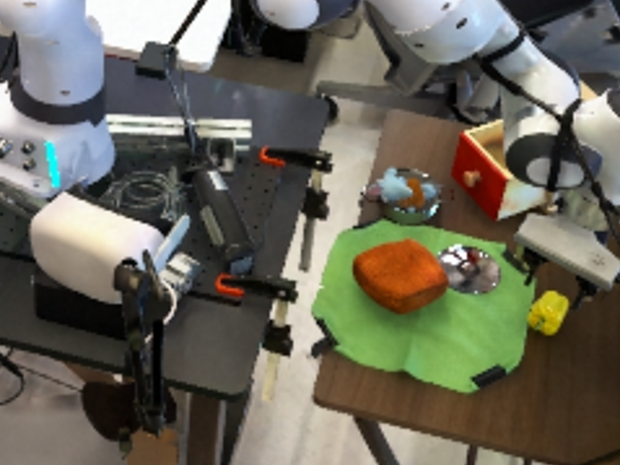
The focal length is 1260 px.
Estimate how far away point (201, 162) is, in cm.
178.1
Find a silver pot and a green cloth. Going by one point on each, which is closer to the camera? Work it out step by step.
Silver pot: pixel (426, 209), depth ≈ 193.3 cm
Green cloth: pixel (450, 359), depth ≈ 172.4 cm
Depths: 172.4 < 193.3
Closer to the camera: green cloth
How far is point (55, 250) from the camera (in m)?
1.559
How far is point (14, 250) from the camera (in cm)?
171.6
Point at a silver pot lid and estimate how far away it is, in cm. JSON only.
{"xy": [476, 266], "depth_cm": 184.2}
